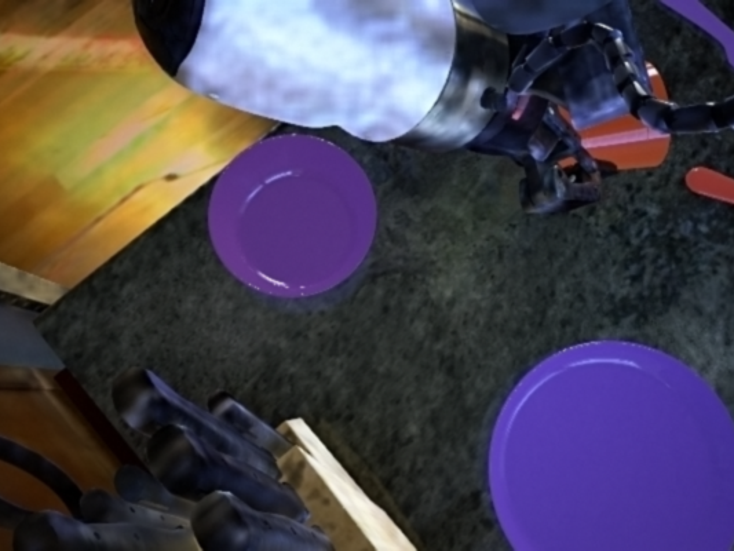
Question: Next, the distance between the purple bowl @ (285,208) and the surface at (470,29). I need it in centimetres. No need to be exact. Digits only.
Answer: 24

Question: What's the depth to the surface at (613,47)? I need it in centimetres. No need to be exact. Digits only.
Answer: 27

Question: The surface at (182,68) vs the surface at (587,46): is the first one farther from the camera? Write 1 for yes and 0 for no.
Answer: 0

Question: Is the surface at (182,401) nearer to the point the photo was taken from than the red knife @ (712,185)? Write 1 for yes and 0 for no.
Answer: 1

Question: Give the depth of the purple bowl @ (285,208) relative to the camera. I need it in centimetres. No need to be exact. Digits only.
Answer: 53

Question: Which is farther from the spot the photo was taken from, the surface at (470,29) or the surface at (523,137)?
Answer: surface at (523,137)

